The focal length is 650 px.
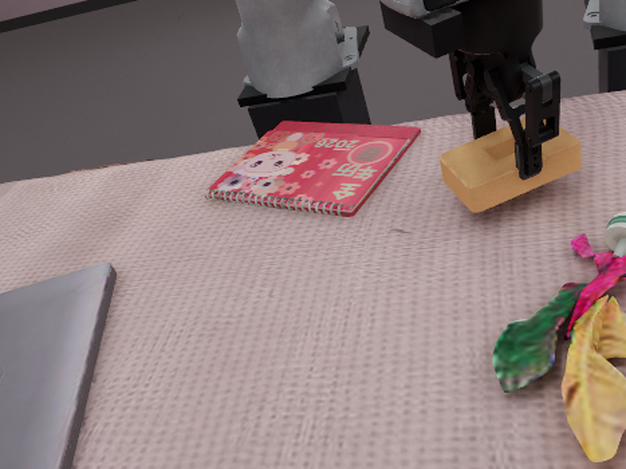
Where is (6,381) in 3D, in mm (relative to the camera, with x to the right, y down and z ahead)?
(-284, 137, 607)

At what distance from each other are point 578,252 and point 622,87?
410 millimetres

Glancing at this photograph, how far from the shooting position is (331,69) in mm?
964

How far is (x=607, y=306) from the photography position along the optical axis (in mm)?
476

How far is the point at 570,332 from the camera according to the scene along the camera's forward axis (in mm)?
455

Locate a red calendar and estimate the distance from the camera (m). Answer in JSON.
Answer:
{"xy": [287, 154], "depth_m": 0.819}

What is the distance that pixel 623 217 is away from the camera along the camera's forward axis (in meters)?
0.514

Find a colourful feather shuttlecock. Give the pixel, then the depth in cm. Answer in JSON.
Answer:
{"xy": [607, 417], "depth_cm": 39.5}

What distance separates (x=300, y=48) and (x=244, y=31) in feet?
0.296

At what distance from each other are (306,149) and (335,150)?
0.142 ft

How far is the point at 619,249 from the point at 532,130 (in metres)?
0.117

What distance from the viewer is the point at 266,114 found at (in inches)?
39.05

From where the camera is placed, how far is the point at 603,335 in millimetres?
456

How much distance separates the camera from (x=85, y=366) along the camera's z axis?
593 mm

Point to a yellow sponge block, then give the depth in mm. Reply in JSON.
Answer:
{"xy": [491, 172], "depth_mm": 583}

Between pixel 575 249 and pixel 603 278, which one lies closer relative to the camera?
pixel 603 278

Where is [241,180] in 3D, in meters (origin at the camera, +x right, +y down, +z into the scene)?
(-0.086, -0.065, 0.800)

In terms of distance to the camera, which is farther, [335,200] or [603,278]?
[335,200]

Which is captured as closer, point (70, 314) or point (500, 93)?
point (500, 93)

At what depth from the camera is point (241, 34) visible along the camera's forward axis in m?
0.974
